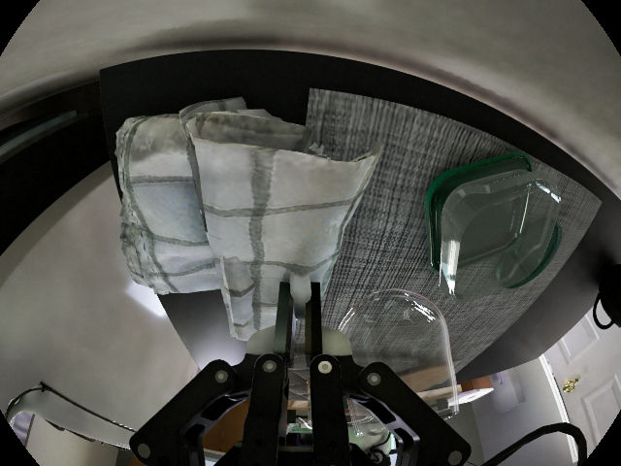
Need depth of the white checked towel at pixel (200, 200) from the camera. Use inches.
3.6
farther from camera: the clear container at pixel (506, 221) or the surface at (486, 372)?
surface at (486, 372)
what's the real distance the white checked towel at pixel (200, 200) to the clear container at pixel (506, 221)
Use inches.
7.7
